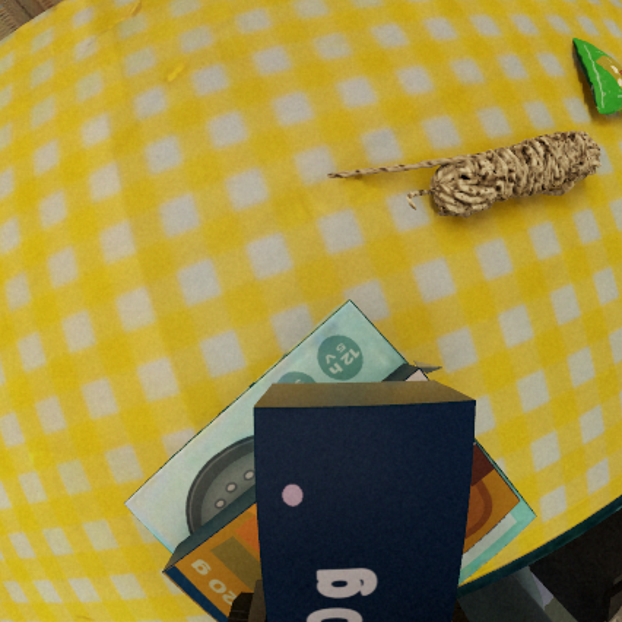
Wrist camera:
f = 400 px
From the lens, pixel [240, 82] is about 0.29 m away.
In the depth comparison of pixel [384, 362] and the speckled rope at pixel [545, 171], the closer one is pixel [384, 362].
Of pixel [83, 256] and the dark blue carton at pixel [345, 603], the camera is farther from pixel [83, 256].
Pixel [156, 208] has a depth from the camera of 0.28 m.
